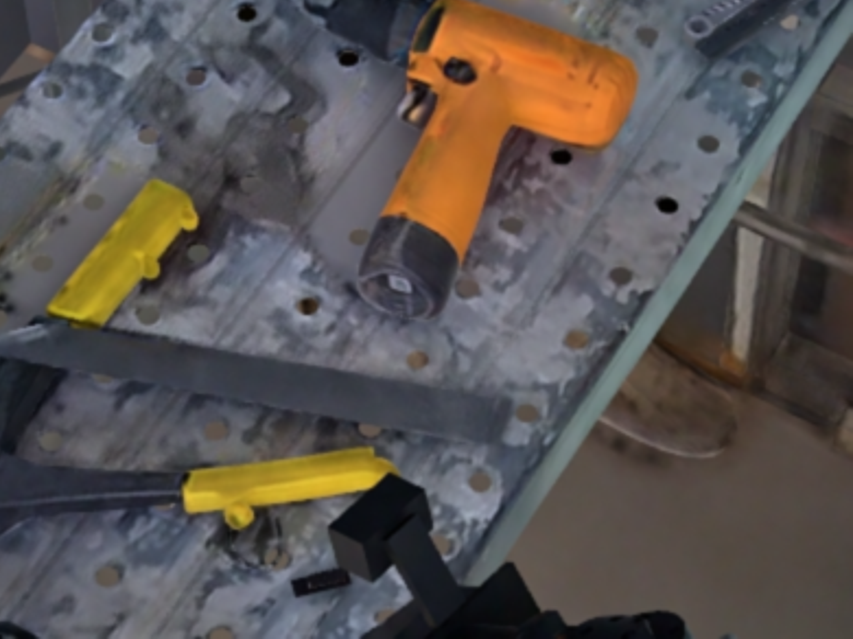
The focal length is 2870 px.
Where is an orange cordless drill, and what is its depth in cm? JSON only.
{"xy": [466, 82], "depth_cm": 161.0}
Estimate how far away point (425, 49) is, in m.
1.629
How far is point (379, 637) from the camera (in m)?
1.380
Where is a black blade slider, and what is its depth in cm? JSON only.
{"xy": [320, 578], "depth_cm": 146.6}
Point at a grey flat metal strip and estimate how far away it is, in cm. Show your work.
Position in the image: (169, 364)
Edges: (9, 332), (489, 423)
Span in pixels = √((489 - 9)² + (423 - 332)²) = 489 px
True span ≈ 26.1 cm
Depth = focal length · true span / span in pixels = 2870 · 26.1 / 489 = 153.2 cm
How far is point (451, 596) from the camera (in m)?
1.289
